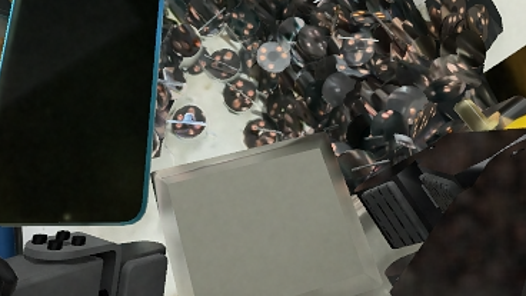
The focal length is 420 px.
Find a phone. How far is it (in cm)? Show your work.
Pixel: (93, 107)
Edge pixels: (0, 65), (158, 78)
Span in pixels = √((158 - 0)² + (78 - 65)²) = 159 px
Actual span ≈ 7.6 cm
Depth = focal length × actual span / span in pixels = 420 × 7.6 / 159 = 20.1 cm
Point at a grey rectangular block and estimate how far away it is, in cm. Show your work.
Pixel: (308, 236)
Edge pixels: (170, 260), (352, 201)
Span in pixels = √((352 - 170)² + (260 - 201)²) = 191 px
Actual span ≈ 6.8 cm
Depth = focal length × actual span / span in pixels = 420 × 6.8 / 191 = 15.0 cm
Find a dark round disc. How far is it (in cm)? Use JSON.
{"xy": [186, 42], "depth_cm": 32.2}
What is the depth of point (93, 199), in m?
0.185
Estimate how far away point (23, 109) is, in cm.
19.6
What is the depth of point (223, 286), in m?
0.135
